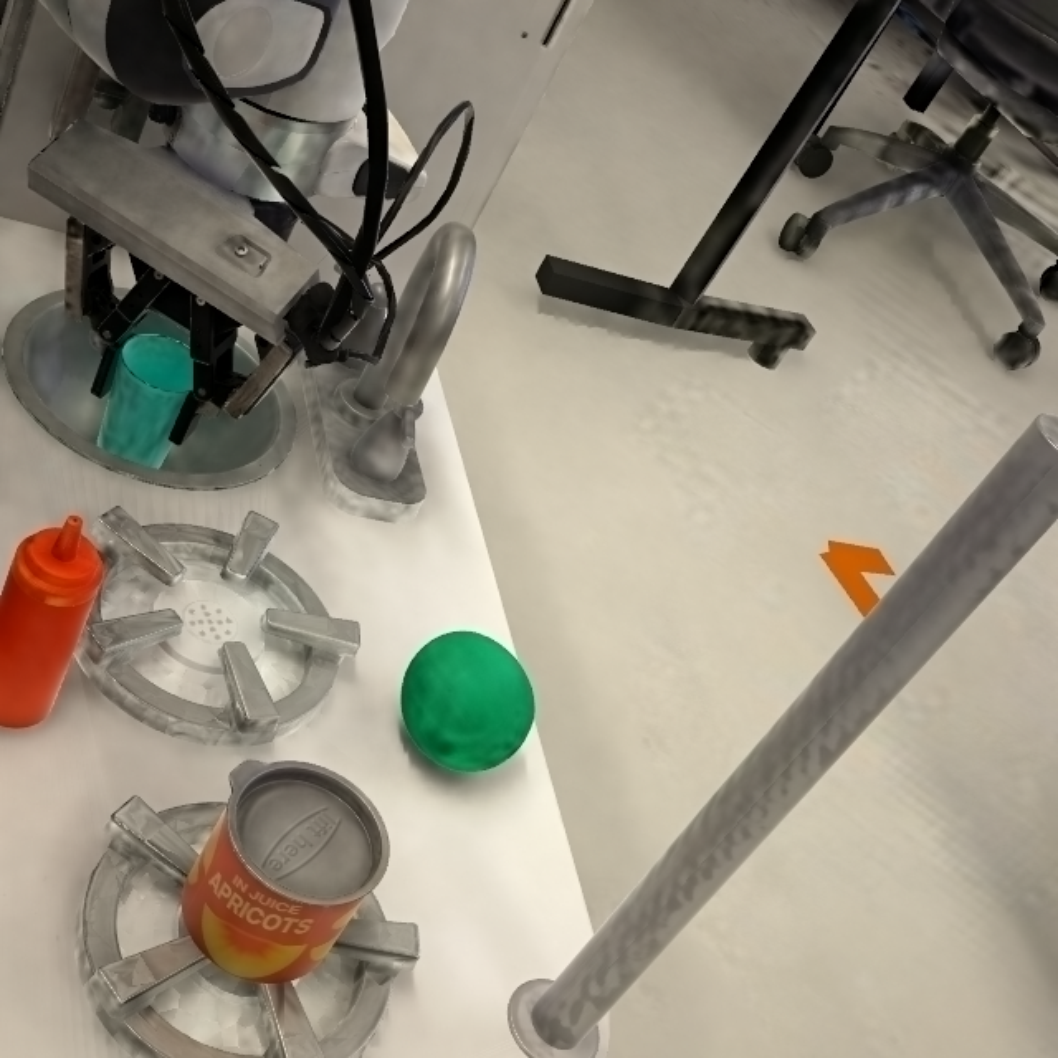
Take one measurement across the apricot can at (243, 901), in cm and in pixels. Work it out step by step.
Real size: about 6.2 cm
Opposite edges: (191, 868), (326, 953)
Size in pixels = sqrt((326 - 191)^2 + (953 - 868)^2) = 160 px
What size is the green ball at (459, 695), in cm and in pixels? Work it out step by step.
Real size: about 6.7 cm
Opposite edges: (416, 652), (515, 752)
Size in pixels = sqrt((515 - 416)^2 + (752 - 652)^2) = 141 px
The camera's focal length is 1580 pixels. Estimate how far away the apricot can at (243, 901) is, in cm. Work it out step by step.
Distance = focal length * real size / size in pixels = 1580 * 6.2 / 160 = 61.2 cm
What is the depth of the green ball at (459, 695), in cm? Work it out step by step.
Distance = focal length * real size / size in pixels = 1580 * 6.7 / 141 = 75.1 cm
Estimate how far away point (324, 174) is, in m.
0.769
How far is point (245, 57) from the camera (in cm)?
65.9
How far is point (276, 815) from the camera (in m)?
0.609
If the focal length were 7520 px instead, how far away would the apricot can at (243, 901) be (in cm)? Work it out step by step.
Distance = focal length * real size / size in pixels = 7520 * 6.2 / 160 = 291.4 cm
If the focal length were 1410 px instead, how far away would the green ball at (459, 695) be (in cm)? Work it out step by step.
Distance = focal length * real size / size in pixels = 1410 * 6.7 / 141 = 67.0 cm
